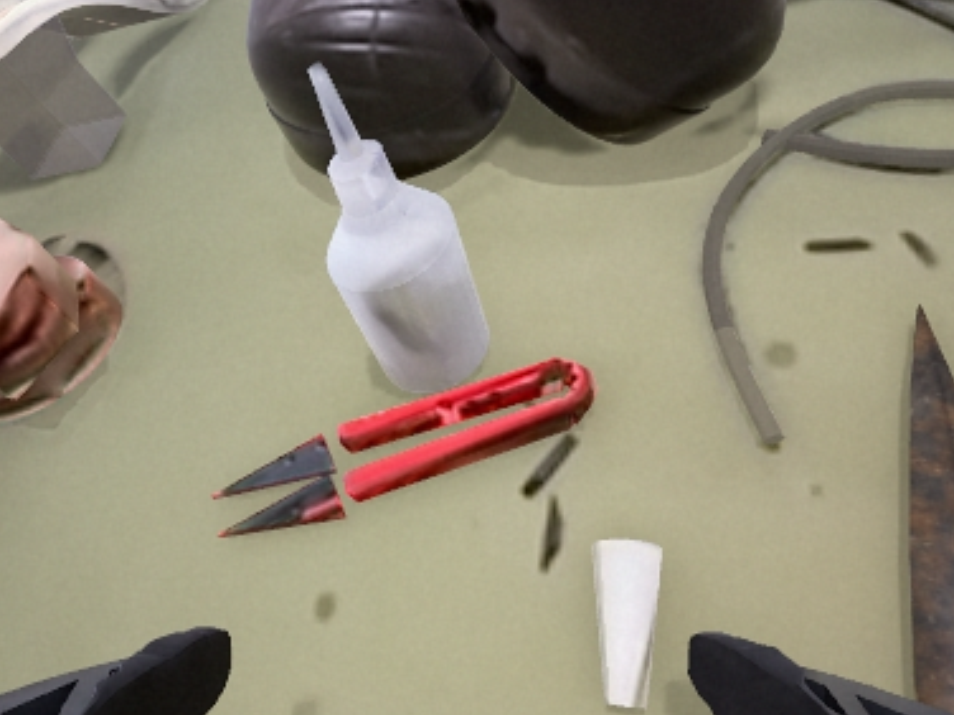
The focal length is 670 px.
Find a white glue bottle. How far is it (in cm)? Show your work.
Position in the image: (435, 292)
Edges: (353, 315), (467, 261)
Span in the image = √((467 - 353)² + (315 - 261)²) = 126 px
Physical span ≈ 3.3 cm
Depth = focal length × physical span / span in the image = 670 × 3.3 / 126 = 17.5 cm
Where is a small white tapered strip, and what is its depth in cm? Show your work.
Position in the image: (622, 635)
Edges: (626, 540), (626, 707)
Span in the image = 707 - 540 = 167 px
Physical span ≈ 3.4 cm
Depth = focal length × physical span / span in the image = 670 × 3.4 / 167 = 13.6 cm
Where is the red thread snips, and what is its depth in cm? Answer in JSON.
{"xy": [496, 432], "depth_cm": 18.0}
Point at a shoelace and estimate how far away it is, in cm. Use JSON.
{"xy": [838, 107], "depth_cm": 21.2}
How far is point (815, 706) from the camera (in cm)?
8.0
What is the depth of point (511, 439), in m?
0.180
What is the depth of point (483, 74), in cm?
23.4
